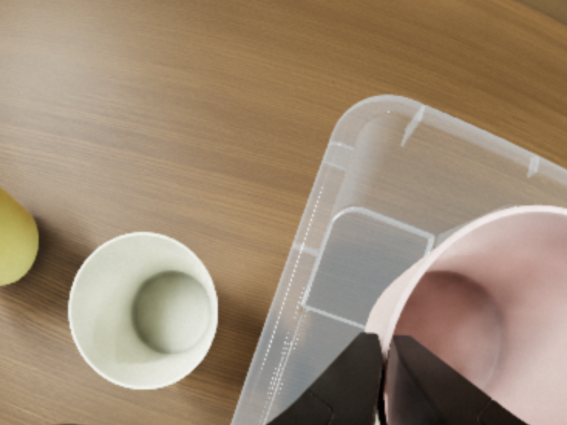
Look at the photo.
<question>Depth of the white cup near 161,336 from the viewer in centimetres?</question>
<answer>31</answer>
<question>Tell me the distance from the viewpoint to point 230,280. Measure in centimetres.</question>
<answer>32</answer>
<question>In this picture, how far from the camera is point 8,322 in centimetres?</question>
<answer>31</answer>
<question>Determine whether point 136,0 is located at a distance greater than 23 centimeters from the camera.</question>
<answer>yes</answer>
